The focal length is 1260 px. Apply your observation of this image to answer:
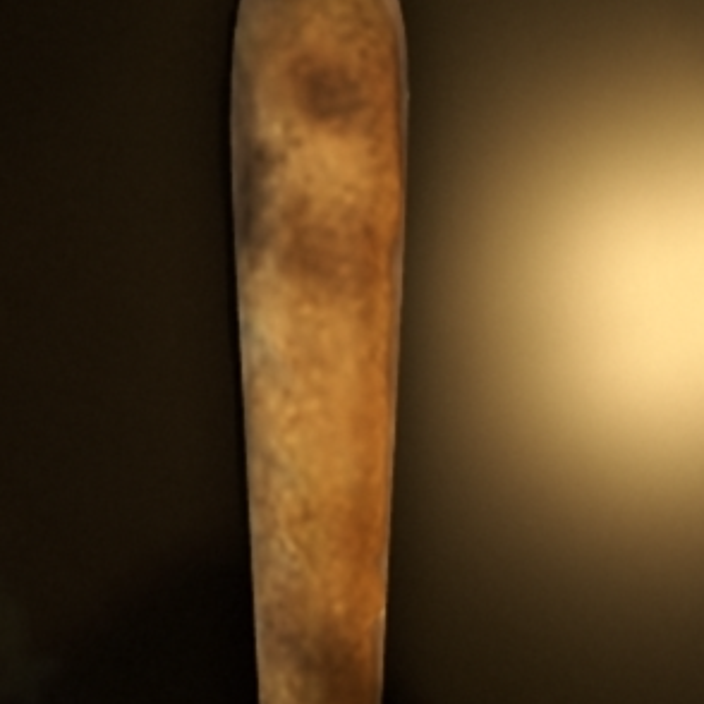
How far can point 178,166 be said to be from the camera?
204 millimetres

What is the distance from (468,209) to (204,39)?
0.049m

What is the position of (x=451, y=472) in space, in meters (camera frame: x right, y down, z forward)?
(0.016, 0.020, 0.203)

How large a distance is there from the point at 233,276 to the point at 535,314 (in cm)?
4.9

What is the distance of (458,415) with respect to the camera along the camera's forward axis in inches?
8.00

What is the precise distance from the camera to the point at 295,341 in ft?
0.633

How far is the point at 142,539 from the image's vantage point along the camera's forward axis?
0.202 metres

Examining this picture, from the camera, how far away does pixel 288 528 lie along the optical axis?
193 millimetres

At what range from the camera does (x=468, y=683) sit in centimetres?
20.2

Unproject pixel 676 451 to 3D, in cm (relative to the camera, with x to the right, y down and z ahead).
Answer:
(5.2, 1.6, 20.3)

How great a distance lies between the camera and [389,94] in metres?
0.195

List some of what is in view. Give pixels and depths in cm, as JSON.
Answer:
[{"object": "wooden spoon", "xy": [290, 56], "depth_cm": 19.4}]

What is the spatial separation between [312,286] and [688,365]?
0.203 ft

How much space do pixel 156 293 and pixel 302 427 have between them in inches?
1.30

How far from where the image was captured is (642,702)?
20.3 centimetres
